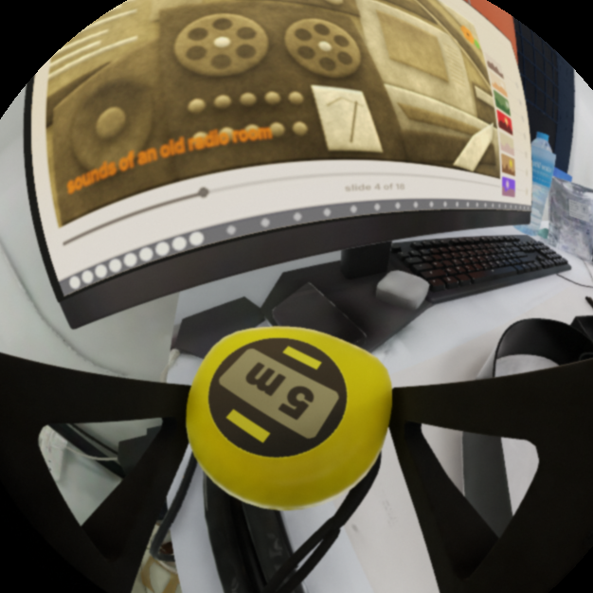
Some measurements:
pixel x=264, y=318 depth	26.3 cm
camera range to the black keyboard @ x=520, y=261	29.3 cm
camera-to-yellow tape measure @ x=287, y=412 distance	6.2 cm
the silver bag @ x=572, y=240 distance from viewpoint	35.6 cm
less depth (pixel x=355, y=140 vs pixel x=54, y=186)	Pixel x=54, y=186
